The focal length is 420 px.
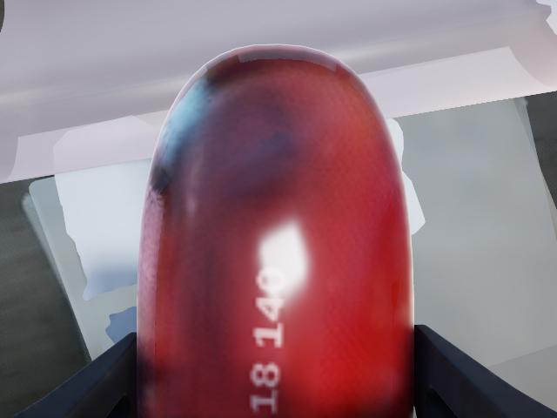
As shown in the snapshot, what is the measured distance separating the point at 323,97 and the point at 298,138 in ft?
0.038

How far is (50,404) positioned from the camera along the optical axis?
0.074 metres

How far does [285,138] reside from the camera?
0.297ft

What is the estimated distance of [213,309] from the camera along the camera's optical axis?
90 millimetres

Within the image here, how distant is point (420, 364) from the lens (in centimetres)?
10.2

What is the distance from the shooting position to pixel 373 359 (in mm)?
94

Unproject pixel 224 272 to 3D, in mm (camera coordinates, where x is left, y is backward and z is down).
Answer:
(11, -89, 13)

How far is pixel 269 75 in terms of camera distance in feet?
0.307

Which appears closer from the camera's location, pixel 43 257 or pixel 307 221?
pixel 307 221

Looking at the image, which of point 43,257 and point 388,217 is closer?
point 388,217

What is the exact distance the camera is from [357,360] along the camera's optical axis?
93 mm

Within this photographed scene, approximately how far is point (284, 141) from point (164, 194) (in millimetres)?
29

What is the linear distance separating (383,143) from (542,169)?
0.147 meters

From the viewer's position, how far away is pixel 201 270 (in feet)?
0.295

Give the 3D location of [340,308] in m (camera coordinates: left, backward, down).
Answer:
(-0.013, -0.091, 0.021)

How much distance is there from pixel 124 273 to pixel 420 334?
0.128 m
